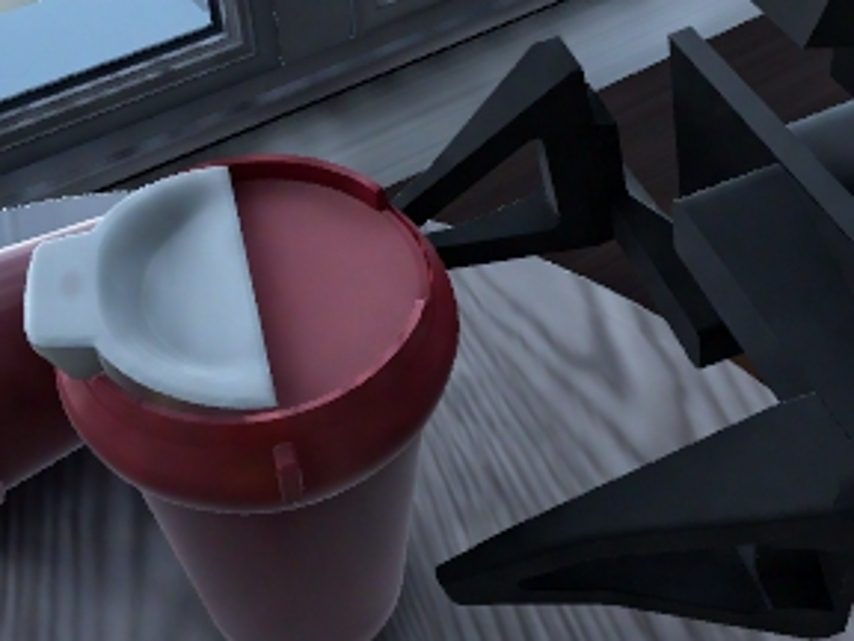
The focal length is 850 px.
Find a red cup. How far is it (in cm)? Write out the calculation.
Pixel: (306, 342)
Endpoints: (133, 483), (456, 306)
Size in the image = sqrt((456 - 133)^2 + (483 - 306)^2) = 368 px
True size: about 7.2 cm
Distance from the camera = focal length * true size / size in the image = 850 * 7.2 / 368 = 16.6 cm
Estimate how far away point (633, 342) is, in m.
0.325
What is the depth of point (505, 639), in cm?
25.1
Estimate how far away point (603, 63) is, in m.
0.633
